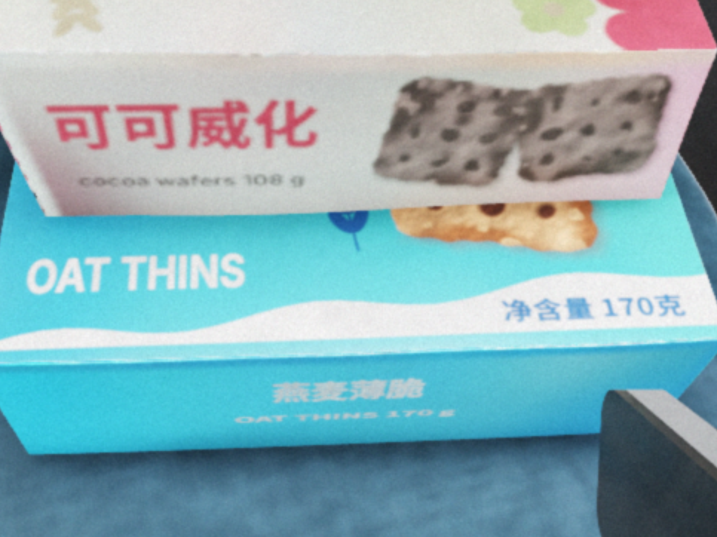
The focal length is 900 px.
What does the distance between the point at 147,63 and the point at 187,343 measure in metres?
0.06

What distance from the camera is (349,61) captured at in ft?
0.58

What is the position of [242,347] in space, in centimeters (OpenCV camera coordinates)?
(-2.5, 1.7, 19.1)

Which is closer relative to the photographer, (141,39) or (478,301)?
(141,39)

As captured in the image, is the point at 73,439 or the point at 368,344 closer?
the point at 368,344

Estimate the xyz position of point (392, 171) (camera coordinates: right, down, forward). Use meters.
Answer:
(0.008, -0.022, 0.202)

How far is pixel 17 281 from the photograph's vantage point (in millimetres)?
195

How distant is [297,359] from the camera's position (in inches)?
7.54

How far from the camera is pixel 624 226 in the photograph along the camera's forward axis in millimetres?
214

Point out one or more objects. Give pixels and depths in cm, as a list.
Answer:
- blue cookie box (297, 359): 19.2 cm

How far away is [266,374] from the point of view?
196 mm

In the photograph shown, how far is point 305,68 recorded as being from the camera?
177 mm

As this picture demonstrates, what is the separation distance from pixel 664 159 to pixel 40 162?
139 millimetres

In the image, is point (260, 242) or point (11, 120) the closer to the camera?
point (11, 120)

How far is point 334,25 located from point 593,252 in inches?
3.11

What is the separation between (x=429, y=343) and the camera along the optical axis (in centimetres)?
19.4

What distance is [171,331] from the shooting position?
0.628 ft

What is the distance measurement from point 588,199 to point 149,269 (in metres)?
0.10
